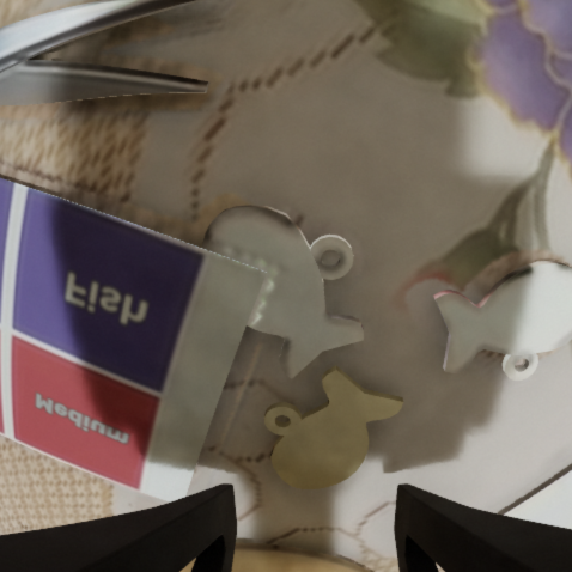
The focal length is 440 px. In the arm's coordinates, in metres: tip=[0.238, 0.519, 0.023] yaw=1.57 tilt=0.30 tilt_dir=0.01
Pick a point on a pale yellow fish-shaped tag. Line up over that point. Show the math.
Pale yellow fish-shaped tag: pixel (299, 454)
Spot straight below the gripper: (315, 469)
Error right in the picture: about -0.004 m
Error up in the picture: about 0.006 m
Picture right, in the arm's axes = (cos(yaw), sin(yaw)) = (cos(1.57), sin(1.57)) = (0.001, 1.000)
Picture up, in the arm's axes = (-sin(yaw), cos(yaw)) = (-1.000, 0.001)
Move = error right * picture right + error up * picture up = -0.004 * (0.001, 1.000) + 0.006 * (-1.000, 0.001) = (-0.006, -0.004) m
Goal = tip + move = (0.238, 0.519) + (-0.006, -0.004) = (0.232, 0.515) m
Distance to move = sqrt((-0.006)^2 + (-0.004)^2) = 0.007 m
Lined up already (within 0.02 m)? 0.007 < 0.02, so yes
